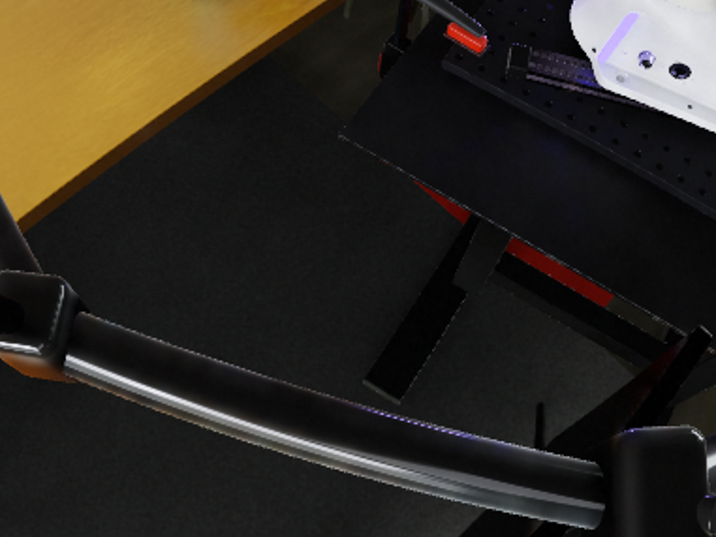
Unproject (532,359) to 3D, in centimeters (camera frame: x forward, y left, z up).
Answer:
(139.0, -34.9, -18.8)

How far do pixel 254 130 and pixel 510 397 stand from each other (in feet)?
2.63

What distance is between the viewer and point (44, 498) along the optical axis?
1221mm

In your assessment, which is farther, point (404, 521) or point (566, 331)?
point (566, 331)

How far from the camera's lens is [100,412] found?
129.7cm

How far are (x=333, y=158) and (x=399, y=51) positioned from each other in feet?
2.61

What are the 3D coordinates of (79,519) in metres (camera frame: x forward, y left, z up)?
(1.213, 0.512, -0.487)

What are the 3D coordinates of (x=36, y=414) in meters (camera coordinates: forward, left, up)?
(1.283, 0.625, -0.304)

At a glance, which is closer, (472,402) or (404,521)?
(404,521)

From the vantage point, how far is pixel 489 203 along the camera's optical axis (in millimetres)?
633

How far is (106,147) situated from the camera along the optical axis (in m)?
0.69

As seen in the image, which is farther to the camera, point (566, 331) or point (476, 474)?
point (566, 331)

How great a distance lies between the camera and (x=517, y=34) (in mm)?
697

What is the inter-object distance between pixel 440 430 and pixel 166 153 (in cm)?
140.3

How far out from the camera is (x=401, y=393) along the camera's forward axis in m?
1.31

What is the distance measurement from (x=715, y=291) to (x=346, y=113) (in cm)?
111.7

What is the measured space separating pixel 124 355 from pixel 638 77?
1.948ft

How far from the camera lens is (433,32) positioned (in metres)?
0.71

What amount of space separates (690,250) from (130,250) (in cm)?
113.0

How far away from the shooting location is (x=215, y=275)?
1.42m

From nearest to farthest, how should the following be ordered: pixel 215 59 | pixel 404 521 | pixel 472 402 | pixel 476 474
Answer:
pixel 476 474
pixel 215 59
pixel 404 521
pixel 472 402

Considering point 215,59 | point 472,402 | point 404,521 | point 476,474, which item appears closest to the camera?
point 476,474

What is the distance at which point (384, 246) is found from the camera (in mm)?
1469
